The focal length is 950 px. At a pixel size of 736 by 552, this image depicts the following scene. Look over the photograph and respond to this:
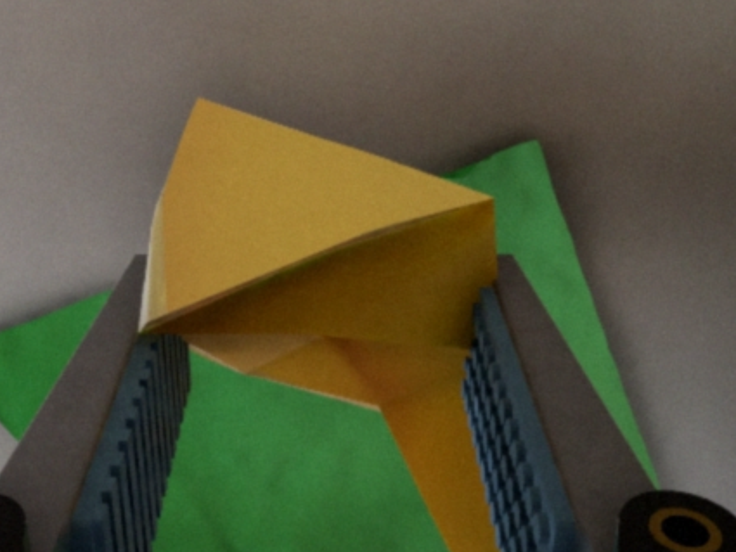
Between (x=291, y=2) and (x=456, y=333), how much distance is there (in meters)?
0.073

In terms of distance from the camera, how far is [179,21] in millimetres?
174

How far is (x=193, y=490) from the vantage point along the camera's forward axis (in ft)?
0.840

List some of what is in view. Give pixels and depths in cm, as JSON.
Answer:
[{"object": "yellow folded paper", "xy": [348, 322], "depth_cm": 13.2}]

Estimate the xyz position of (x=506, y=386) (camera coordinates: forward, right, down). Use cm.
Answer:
(11.9, 1.7, 1.4)

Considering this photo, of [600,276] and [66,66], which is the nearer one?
[66,66]

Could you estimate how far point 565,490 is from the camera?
0.322ft

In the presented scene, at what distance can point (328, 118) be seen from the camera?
189mm

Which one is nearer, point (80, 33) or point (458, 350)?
point (458, 350)

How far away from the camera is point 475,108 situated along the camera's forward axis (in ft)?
0.620

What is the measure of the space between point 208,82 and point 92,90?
0.023 m

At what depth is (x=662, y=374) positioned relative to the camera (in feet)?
0.788

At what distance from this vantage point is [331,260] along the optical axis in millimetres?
130

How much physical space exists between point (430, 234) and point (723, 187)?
98 millimetres

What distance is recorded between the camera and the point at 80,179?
0.637ft

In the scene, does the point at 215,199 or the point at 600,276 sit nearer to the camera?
the point at 215,199

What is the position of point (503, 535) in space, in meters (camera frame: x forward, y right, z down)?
(0.118, 0.016, 0.032)
